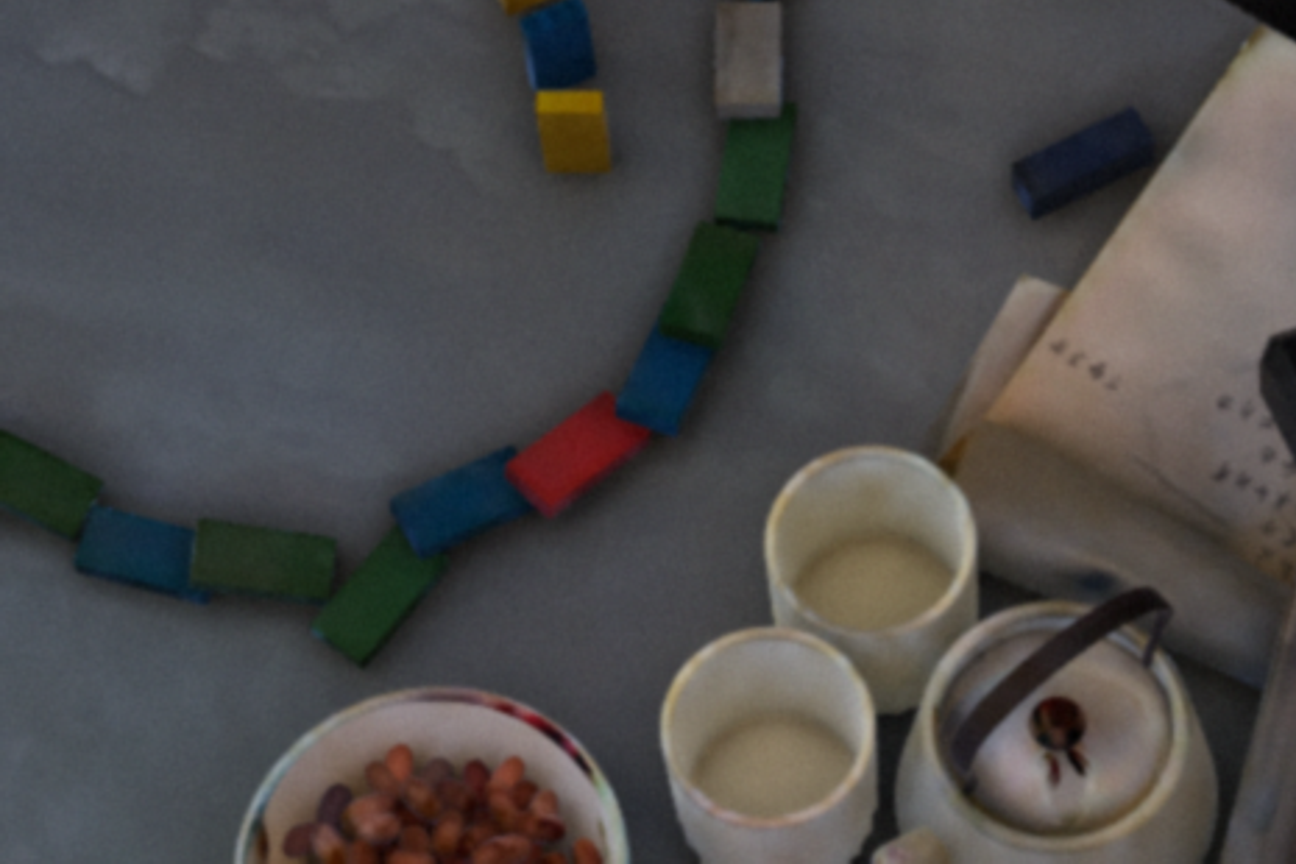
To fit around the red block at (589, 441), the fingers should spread 0.02 m.
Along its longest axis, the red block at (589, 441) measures 0.04 m.
